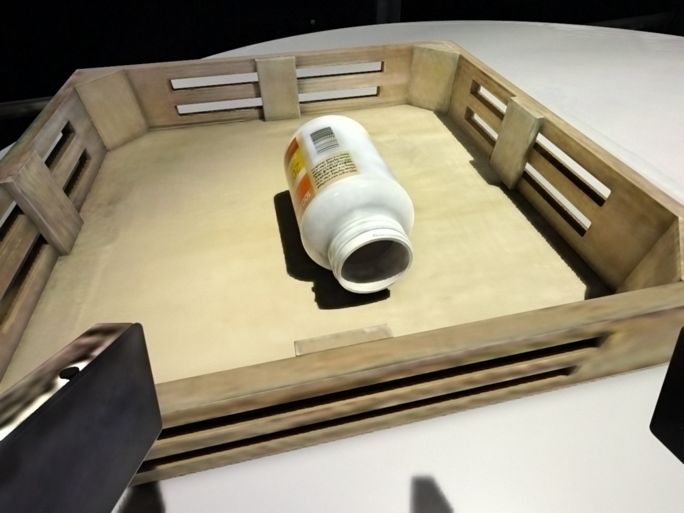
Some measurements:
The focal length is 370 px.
Between the white bottle at pixel (350, 193) and the spot at pixel (294, 440), the greater distance from the camera belongs to the white bottle at pixel (350, 193).
The distance separating the white bottle at pixel (350, 193) and the spot at pixel (294, 440) is roughly 10 centimeters.
The depth at the spot at pixel (666, 416) is 6 centimeters.
Straight-line distance, the spot at pixel (161, 201) to the spot at pixel (607, 242): 26 centimeters.
Comparing how far the spot at pixel (607, 242) and the spot at pixel (161, 201) are from the camera, the nearer is the spot at pixel (607, 242).
